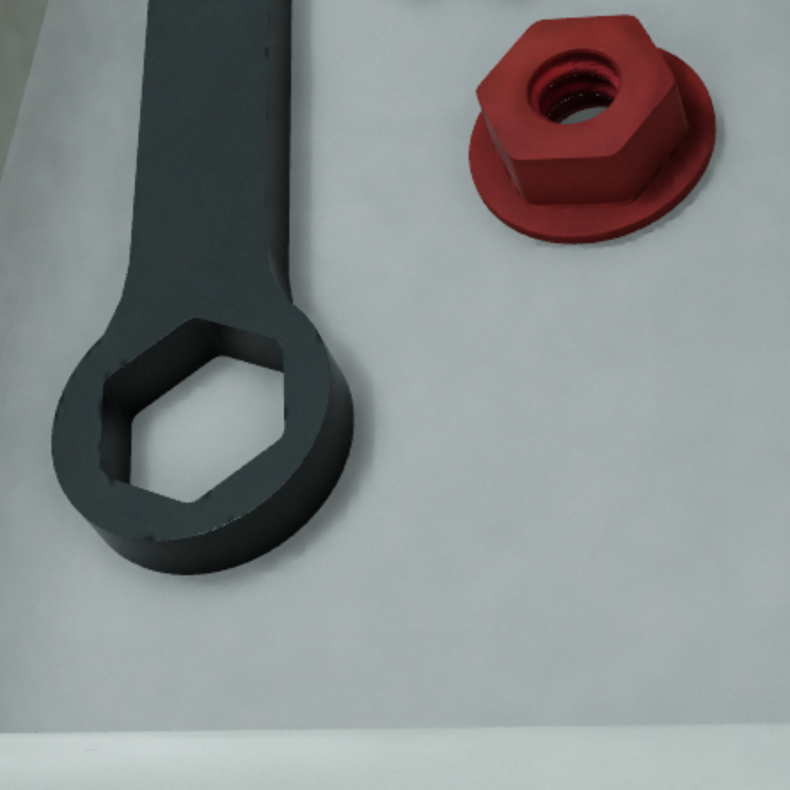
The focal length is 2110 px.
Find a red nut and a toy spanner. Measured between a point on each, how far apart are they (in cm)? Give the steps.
Red nut: at (576, 173), depth ≈ 27.0 cm
Toy spanner: at (224, 185), depth ≈ 28.4 cm
Gap across the image ≈ 4.6 cm
Depth gap = 28.4 − 27.0 = 1.4 cm
Total distance = √(gap across the image² + depth gap²) = √(4.6² + 1.4²) = 4.8 cm
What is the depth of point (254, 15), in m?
0.300
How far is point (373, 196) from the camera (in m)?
0.290
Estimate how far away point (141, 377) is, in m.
0.276
